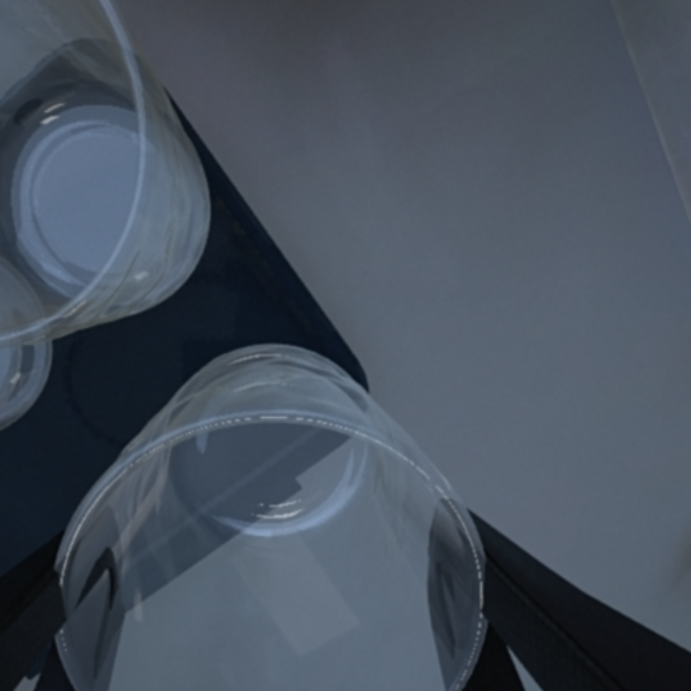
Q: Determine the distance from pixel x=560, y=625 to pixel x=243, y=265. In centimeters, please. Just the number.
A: 14.0
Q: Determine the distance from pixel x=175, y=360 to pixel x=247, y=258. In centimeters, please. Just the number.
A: 4.3
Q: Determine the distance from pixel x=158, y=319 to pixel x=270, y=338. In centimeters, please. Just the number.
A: 3.9
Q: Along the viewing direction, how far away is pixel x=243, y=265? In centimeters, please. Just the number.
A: 17.1
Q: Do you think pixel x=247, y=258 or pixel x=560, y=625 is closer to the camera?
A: pixel x=560, y=625
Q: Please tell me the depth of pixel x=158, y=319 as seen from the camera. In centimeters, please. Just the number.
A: 16.8
